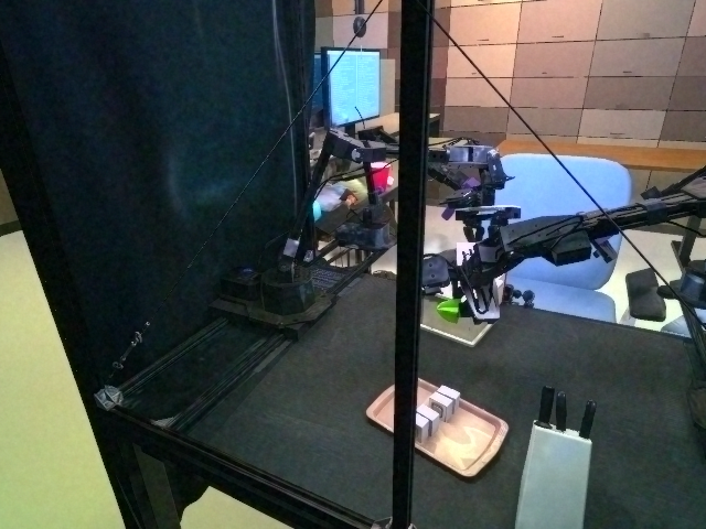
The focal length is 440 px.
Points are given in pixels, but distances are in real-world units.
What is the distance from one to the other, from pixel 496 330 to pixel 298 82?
2.750 ft

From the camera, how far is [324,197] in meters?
1.856

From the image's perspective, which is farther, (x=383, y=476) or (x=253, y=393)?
(x=253, y=393)

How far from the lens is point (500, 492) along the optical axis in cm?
65.7

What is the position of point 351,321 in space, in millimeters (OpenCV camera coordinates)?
(-4, 143, 1104)

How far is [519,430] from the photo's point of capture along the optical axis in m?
0.766

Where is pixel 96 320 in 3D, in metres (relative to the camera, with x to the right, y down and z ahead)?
(-0.470, 0.102, 0.805)

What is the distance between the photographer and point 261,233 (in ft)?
4.075

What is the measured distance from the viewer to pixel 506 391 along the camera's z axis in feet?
2.810

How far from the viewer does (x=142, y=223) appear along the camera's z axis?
33.44 inches

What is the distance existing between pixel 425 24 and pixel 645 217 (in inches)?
18.02

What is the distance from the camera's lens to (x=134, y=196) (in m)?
0.822

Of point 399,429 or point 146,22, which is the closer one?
point 399,429

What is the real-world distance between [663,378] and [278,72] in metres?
1.126

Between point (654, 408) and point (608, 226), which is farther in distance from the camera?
point (654, 408)

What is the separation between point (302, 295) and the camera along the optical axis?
3.422ft

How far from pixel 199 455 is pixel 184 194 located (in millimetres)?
603
